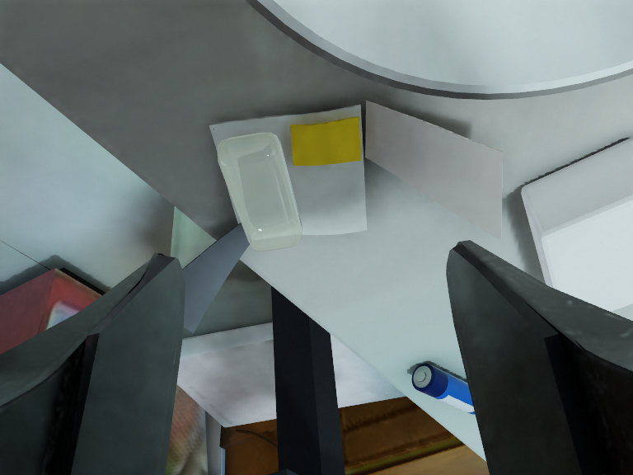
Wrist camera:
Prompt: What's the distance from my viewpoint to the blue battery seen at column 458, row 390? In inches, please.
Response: 12.7 inches

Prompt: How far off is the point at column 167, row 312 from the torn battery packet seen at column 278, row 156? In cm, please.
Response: 6.8 centimetres

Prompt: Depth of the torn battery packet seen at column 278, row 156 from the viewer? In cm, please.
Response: 18.5 centimetres

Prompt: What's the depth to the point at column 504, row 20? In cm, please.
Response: 12.1 centimetres

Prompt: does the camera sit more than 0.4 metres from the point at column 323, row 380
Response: Yes

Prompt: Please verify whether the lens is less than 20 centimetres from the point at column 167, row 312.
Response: Yes

